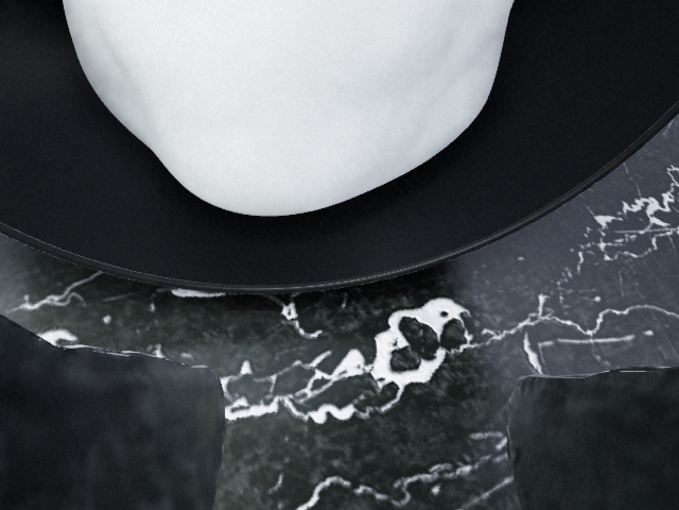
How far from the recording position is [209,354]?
0.231m

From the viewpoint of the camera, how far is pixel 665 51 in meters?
0.212

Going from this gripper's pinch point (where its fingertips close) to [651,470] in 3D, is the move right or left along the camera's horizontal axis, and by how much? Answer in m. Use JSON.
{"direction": "right", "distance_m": 0.023}

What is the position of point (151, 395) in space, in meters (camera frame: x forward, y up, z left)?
(0.072, -0.013, 0.018)

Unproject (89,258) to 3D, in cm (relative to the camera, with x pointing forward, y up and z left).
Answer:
(21.3, -0.1, 7.1)

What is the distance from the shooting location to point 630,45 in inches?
8.79

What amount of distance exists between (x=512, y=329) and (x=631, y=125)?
0.254ft

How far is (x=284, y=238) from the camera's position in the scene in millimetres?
246

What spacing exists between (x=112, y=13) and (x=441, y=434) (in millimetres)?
149

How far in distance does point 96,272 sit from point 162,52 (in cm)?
8.9

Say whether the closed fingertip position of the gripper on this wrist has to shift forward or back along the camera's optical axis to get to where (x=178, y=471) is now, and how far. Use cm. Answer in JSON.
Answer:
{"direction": "back", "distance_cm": 2.5}

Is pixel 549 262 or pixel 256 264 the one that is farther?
pixel 549 262

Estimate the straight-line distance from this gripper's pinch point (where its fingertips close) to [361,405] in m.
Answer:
0.123

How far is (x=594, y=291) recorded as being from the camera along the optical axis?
27.0 centimetres

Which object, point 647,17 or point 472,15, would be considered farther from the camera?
point 647,17

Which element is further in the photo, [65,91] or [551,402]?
[65,91]

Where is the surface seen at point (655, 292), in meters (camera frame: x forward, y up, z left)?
(0.274, -0.014, -0.116)

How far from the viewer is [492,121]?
0.254m

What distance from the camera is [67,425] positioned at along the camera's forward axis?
0.051 meters

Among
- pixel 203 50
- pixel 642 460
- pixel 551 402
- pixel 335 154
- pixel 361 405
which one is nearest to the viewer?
pixel 642 460

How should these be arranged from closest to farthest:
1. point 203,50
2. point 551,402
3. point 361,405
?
point 551,402 < point 203,50 < point 361,405

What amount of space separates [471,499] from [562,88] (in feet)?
0.428

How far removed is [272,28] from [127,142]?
0.095m

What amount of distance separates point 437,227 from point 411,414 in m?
0.060

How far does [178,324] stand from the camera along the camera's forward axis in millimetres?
236

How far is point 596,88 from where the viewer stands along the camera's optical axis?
230mm

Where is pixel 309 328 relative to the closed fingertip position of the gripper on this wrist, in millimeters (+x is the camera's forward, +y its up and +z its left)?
(134, -8, 16)
